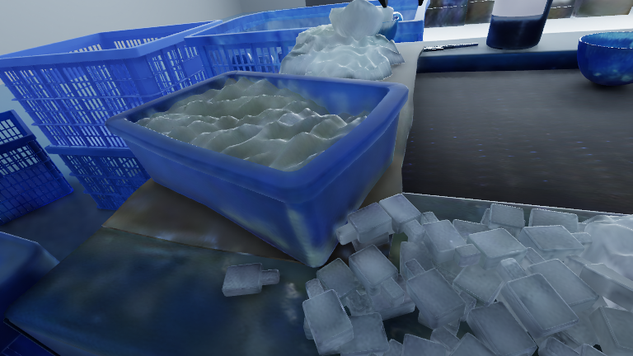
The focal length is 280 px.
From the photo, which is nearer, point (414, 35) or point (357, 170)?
point (357, 170)

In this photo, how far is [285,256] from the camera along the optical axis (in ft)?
0.58

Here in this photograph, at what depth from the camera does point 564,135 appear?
0.31m

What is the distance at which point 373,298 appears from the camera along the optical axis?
0.460ft

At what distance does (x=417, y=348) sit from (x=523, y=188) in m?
0.20

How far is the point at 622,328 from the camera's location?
0.11 m

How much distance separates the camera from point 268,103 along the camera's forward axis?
24.4 centimetres

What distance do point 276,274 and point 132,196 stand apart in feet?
0.53

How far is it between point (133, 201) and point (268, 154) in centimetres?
15.1

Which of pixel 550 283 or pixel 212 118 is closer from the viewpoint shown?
pixel 550 283

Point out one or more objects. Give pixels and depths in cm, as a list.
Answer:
- translucent square block [549, 319]: 11.4 cm
- blue crate [141, 89]: 104.5 cm

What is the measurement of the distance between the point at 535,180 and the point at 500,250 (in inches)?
6.53

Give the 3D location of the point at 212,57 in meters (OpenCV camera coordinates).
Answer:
(-0.407, -0.472, 1.094)

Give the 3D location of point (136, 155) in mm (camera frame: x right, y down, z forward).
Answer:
(-150, -19, 234)

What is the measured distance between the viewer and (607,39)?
16.28 inches

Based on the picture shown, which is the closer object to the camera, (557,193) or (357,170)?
(357,170)

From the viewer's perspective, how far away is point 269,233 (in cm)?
17.0

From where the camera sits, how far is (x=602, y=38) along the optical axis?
1.357 feet
